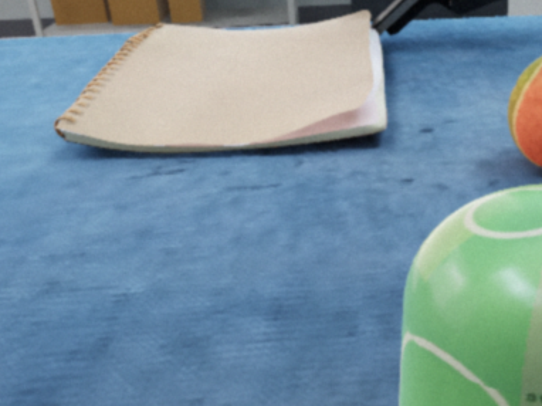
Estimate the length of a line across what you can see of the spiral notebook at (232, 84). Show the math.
Physical size ≈ 14.5 cm
Edges: (79, 95), (384, 74)
Apparent size = √((384 - 79)² + (95 - 74)²) = 306 px
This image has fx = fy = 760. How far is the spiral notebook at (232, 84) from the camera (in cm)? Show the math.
Distance from the camera = focal length × physical size / apparent size = 760 × 14.5 / 306 = 36.0 cm
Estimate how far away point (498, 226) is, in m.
0.119
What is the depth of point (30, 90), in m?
0.432
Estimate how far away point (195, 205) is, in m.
0.286
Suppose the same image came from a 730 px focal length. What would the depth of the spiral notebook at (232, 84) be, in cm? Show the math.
Distance from the camera = focal length × physical size / apparent size = 730 × 14.5 / 306 = 34.6 cm
